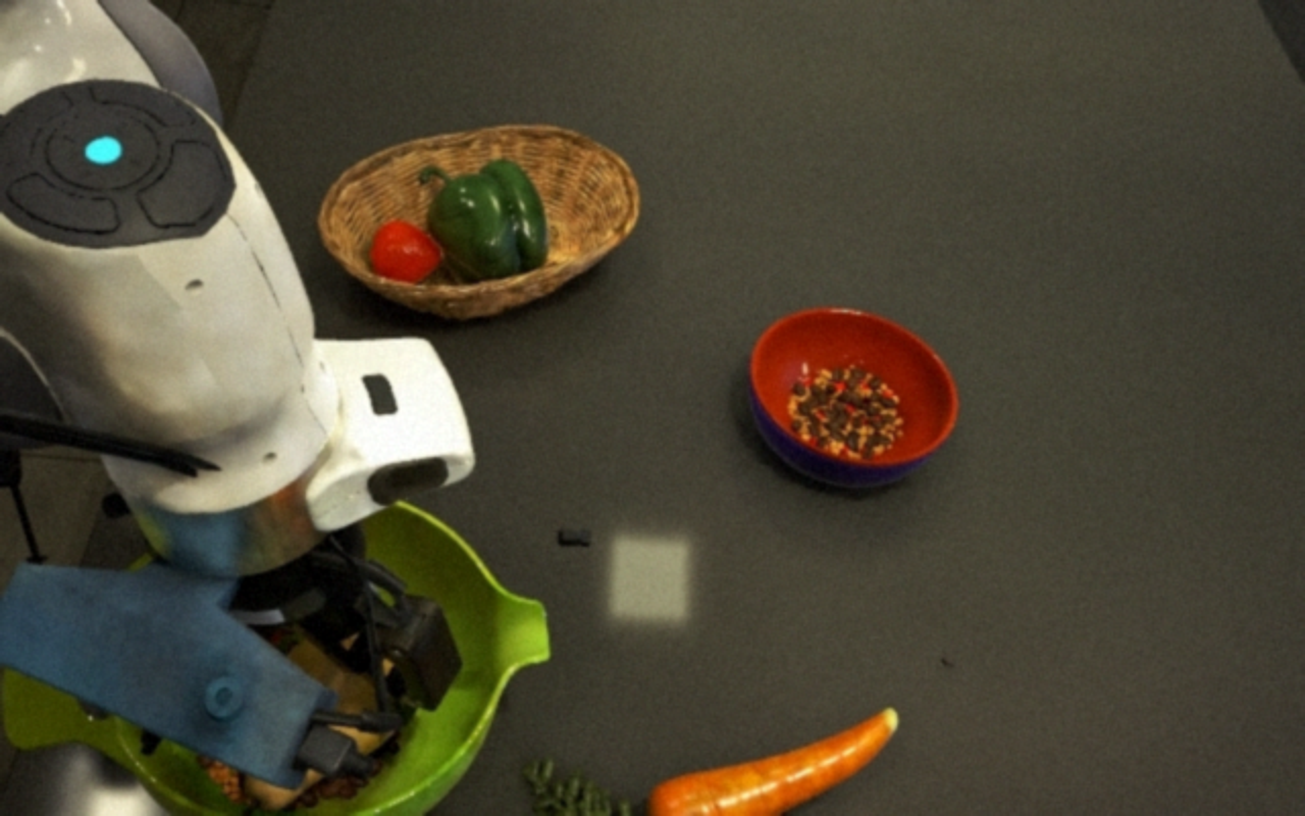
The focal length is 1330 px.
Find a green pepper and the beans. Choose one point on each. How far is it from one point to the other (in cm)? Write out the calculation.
Green pepper: pixel (494, 225), depth: about 86.5 cm
Beans: pixel (853, 441), depth: about 87.3 cm
Offset in the image plane: about 27.4 cm
Depth offset = 87.3 - 86.5 = 0.8 cm
Distance = sqrt(offset in the image plane^2 + depth offset^2) = sqrt(27.4^2 + 0.8^2) = 27.4 cm
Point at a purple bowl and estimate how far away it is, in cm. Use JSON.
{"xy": [773, 435], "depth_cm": 83.6}
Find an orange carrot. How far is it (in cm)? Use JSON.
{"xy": [769, 780], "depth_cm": 66.4}
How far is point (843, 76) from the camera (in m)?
1.184
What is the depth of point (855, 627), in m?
0.790
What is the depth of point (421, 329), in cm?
90.2
